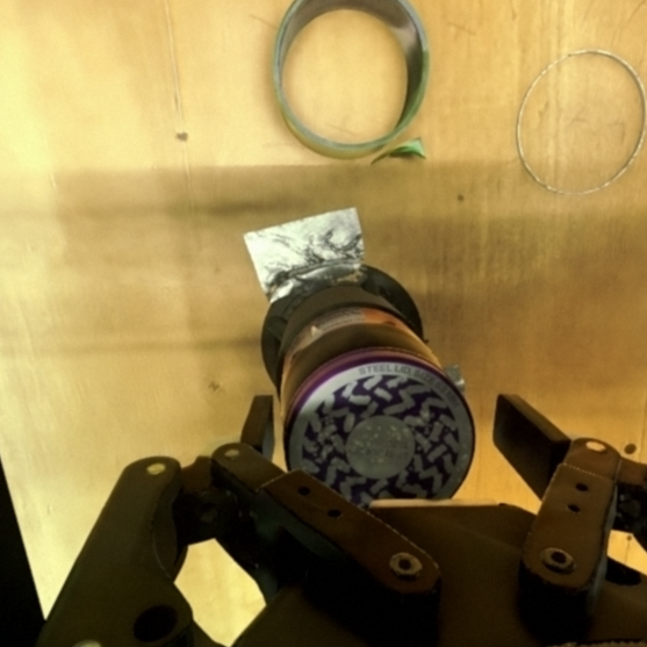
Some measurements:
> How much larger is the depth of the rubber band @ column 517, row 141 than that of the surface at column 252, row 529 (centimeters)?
About 13.4 cm further away.
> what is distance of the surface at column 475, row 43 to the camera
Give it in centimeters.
Approximately 23.6 cm.
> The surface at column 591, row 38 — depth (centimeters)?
Roughly 23.9 cm from the viewpoint.
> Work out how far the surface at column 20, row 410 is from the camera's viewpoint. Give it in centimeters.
Around 26.8 cm.
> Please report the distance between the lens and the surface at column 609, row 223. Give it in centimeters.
I'd estimate 26.3 cm.
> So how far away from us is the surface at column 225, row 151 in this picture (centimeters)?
It's 24.1 cm away.
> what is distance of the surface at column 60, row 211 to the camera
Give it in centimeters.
Looks like 24.3 cm.
